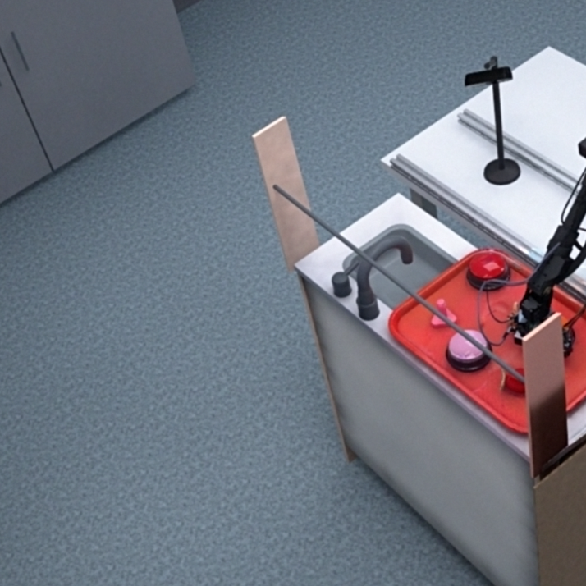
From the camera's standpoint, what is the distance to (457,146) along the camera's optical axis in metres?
2.71

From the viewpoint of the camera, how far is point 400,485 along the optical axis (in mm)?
2856

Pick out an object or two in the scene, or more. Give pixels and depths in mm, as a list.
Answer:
- tap handle (345, 290): 2461 mm

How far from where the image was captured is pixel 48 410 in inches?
133.58

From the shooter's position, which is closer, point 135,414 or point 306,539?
point 306,539

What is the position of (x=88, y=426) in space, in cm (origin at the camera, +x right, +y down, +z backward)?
(-56.4, 36.7, -333.0)

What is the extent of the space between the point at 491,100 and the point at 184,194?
1.38m

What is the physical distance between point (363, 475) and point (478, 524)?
0.54m

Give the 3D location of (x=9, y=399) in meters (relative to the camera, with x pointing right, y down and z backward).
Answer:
(-0.809, 0.303, -3.448)

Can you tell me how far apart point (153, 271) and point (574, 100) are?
147.4cm

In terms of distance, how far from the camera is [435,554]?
287.7 cm

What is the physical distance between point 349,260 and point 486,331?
353 millimetres

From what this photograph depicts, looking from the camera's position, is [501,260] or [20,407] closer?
[501,260]

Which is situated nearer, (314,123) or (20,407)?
(20,407)

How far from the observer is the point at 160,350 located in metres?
3.47

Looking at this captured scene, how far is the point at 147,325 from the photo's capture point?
11.628 ft

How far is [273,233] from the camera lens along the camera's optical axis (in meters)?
3.71

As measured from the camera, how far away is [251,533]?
118.33 inches
